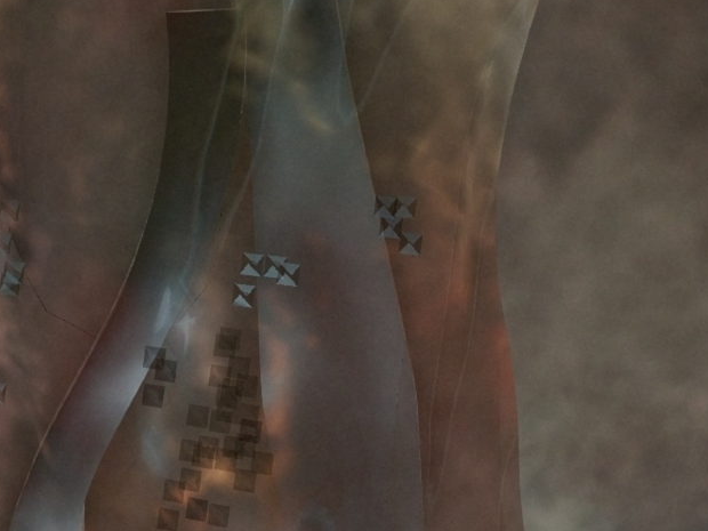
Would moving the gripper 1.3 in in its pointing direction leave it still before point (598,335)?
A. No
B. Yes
A

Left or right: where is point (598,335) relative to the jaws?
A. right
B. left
A

